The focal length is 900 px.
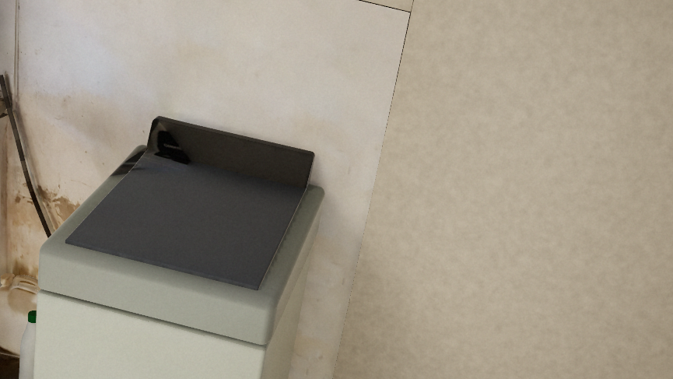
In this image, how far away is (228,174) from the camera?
2.564m

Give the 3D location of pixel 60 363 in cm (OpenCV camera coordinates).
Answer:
(-69.1, 43.6, 223.0)

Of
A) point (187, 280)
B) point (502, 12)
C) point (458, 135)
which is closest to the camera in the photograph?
point (187, 280)

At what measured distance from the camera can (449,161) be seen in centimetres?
248.8

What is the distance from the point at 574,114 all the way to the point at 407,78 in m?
0.449

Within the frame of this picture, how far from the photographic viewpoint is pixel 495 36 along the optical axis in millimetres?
2332

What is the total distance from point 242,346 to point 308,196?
577mm

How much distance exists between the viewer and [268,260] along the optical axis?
2204 mm

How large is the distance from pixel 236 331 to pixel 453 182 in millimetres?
778

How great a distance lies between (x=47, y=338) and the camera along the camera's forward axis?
7.236 feet

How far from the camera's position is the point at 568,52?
7.527 ft

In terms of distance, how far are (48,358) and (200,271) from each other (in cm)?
47.5

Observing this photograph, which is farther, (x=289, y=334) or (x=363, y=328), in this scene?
(x=363, y=328)

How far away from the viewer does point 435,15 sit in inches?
92.84

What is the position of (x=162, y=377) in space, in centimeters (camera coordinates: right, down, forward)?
(-42.6, 46.0, 219.1)

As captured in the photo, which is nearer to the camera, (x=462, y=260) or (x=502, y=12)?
(x=502, y=12)

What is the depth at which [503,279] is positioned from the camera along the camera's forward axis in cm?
256.5

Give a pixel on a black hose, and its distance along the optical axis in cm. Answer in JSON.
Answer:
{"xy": [36, 205], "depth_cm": 293.6}
